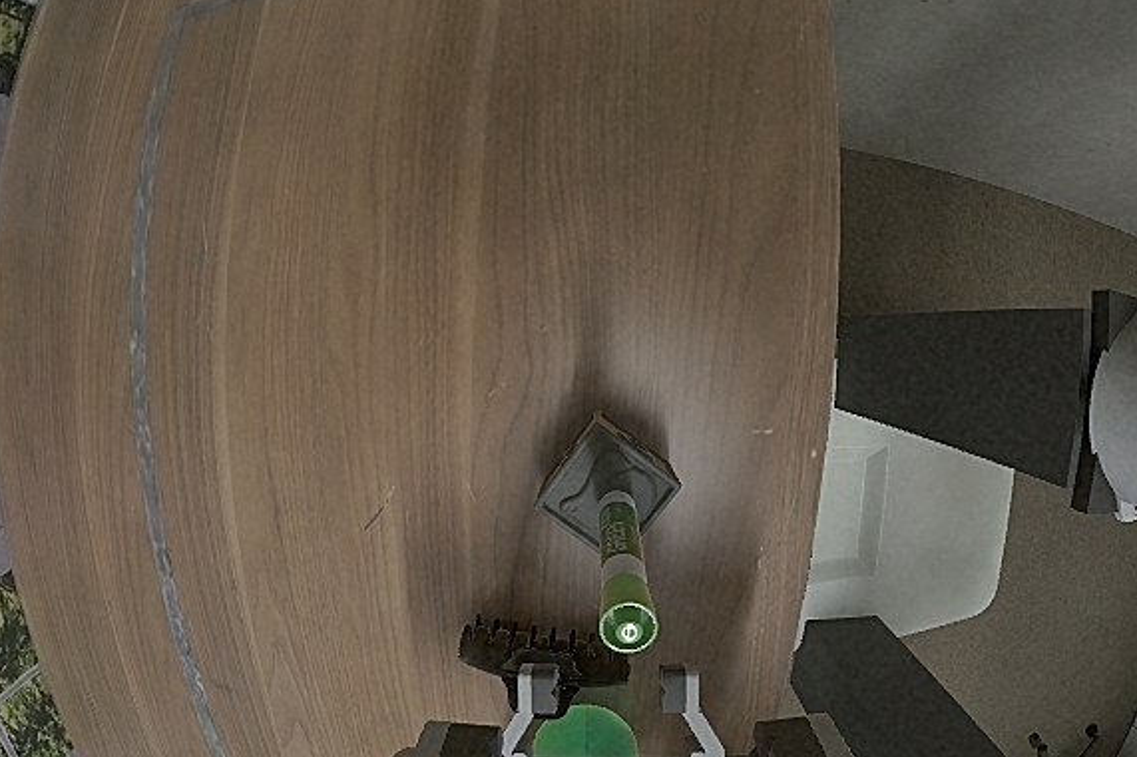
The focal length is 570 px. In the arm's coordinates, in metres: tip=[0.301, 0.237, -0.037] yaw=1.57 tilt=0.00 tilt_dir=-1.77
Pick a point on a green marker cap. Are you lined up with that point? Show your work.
Green marker cap: at (620, 614)
Where the gripper would land: (619, 616)
Gap right in the image ≈ 0.000 m
Gap up in the image ≈ 0.001 m
Image right, in the arm's axes = (cos(yaw), sin(yaw)) = (cos(1.57), sin(1.57)) = (0.001, 1.000)
Image up, in the arm's axes = (-sin(yaw), cos(yaw)) = (-1.000, 0.001)
Move = gap right * image right + gap up * image up = 0.000 * (0.001, 1.000) + 0.001 * (-1.000, 0.001) = (-0.001, 0.000) m
Target = tip + move = (0.301, 0.237) + (-0.001, 0.000) = (0.300, 0.237) m
Distance to move = sqrt((-0.001)^2 + 0.000^2) = 0.001 m
Lined up (within 0.02 m)? 0.001 < 0.02, so yes
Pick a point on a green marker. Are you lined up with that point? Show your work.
Green marker: at (616, 524)
Where the gripper would land: (619, 616)
Gap right in the image ≈ 0.001 m
Gap up in the image ≈ 0.006 m
Image right, in the arm's axes = (cos(yaw), sin(yaw)) = (cos(1.57), sin(1.57)) = (0.001, 1.000)
Image up, in the arm's axes = (-sin(yaw), cos(yaw)) = (-1.000, 0.001)
Move = gap right * image right + gap up * image up = 0.001 * (0.001, 1.000) + 0.006 * (-1.000, 0.001) = (-0.006, 0.001) m
Target = tip + move = (0.301, 0.237) + (-0.006, 0.001) = (0.295, 0.238) m
Distance to move = sqrt((-0.006)^2 + 0.001^2) = 0.006 m
Lined up (within 0.02 m)? 0.006 < 0.02, so yes
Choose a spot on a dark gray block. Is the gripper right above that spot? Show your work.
Dark gray block: at (586, 469)
Where the gripper would land: (619, 616)
Gap right in the image ≈ -0.012 m
Gap up in the image ≈ 0.016 m
Image right, in the arm's axes = (cos(yaw), sin(yaw)) = (cos(1.57), sin(1.57)) = (0.001, 1.000)
Image up, in the arm's axes = (-sin(yaw), cos(yaw)) = (-1.000, 0.001)
Move = gap right * image right + gap up * image up = -0.012 * (0.001, 1.000) + 0.016 * (-1.000, 0.001) = (-0.016, -0.012) m
Target = tip + move = (0.301, 0.237) + (-0.016, -0.012) = (0.285, 0.225) m
Distance to move = sqrt((-0.016)^2 + (-0.012)^2) = 0.02000 m
Lined up (within 0.02 m)? 0.02000 >= 0.02, so no
